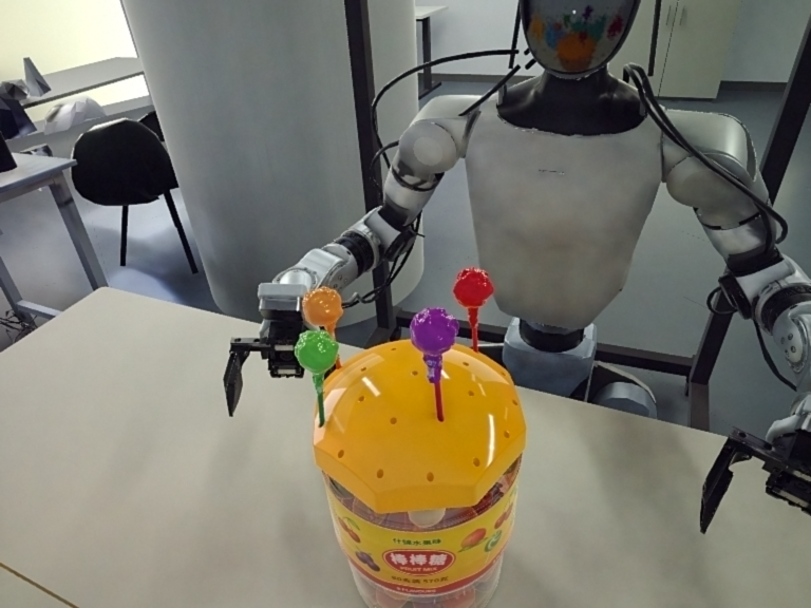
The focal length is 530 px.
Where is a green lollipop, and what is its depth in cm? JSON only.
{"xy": [316, 347], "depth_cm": 31.1}
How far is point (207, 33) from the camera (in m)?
1.520
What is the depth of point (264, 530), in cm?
51.4
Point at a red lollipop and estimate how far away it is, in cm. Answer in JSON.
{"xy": [473, 298], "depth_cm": 36.1}
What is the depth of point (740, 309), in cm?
60.9
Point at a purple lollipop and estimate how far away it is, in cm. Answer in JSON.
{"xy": [435, 325], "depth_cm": 28.8}
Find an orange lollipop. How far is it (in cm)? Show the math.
Position in the image: (320, 302)
Opposite edges: (317, 326), (327, 287)
Span in pixels = √((327 − 317)² + (326 − 287)²) = 40 px
True span ≈ 2.7 cm
Depth = focal length × true span ÷ span in pixels = 530 × 2.7 ÷ 40 = 35.8 cm
